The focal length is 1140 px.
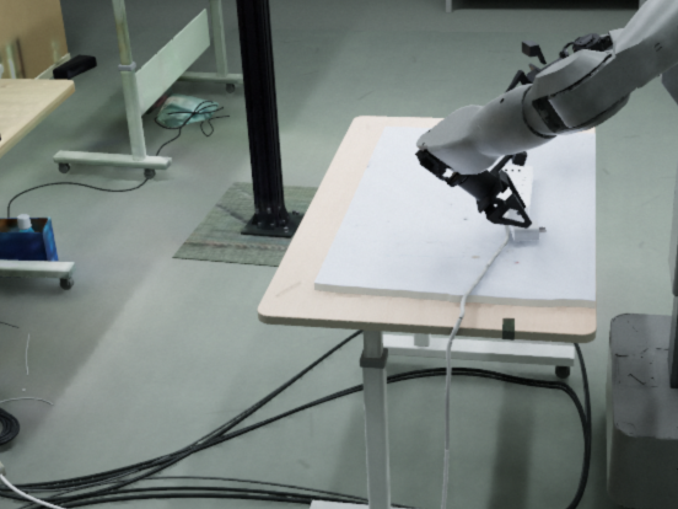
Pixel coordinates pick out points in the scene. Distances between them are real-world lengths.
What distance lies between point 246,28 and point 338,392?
1235 millimetres

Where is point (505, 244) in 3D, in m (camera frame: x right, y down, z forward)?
(0.320, -0.020, 2.181)

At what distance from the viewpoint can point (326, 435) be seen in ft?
9.16

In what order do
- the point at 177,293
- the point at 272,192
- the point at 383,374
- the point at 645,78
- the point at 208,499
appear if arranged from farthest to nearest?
the point at 272,192, the point at 177,293, the point at 208,499, the point at 383,374, the point at 645,78

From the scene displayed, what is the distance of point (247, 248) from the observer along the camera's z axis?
3.69 m

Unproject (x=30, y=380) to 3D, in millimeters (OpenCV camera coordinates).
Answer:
(-832, 339, 3075)

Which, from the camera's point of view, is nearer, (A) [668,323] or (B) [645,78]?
(B) [645,78]

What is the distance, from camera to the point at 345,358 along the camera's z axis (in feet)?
10.16

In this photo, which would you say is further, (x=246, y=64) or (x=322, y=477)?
(x=246, y=64)

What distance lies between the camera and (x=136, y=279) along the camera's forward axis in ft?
11.65

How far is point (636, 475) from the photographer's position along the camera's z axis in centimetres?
237.3

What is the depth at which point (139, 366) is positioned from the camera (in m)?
3.11

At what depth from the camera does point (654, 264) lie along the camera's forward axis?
347.8 cm

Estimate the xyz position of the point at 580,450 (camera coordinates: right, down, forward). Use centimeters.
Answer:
(57.3, 46.5, 269.0)

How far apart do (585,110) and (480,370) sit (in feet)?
4.53

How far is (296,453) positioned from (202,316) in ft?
2.39

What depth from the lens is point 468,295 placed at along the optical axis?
201.9cm

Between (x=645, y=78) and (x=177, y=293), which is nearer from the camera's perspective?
(x=645, y=78)

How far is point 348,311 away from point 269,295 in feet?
0.53

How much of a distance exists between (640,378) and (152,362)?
1330 millimetres

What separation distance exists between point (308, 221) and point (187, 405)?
31.63 inches

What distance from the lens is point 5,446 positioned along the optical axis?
2.82 metres

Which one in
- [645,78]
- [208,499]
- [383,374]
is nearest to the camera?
[645,78]
